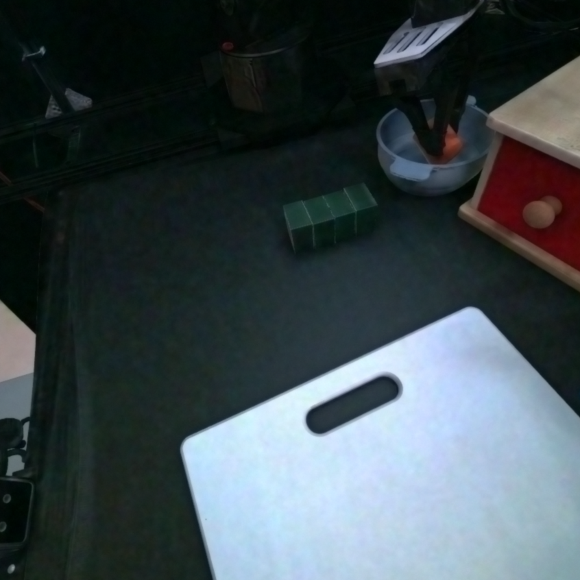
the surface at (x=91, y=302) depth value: 15.7 inches.
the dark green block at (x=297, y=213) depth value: 15.1 inches.
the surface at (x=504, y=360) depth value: 12.0 inches.
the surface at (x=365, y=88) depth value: 21.3 inches.
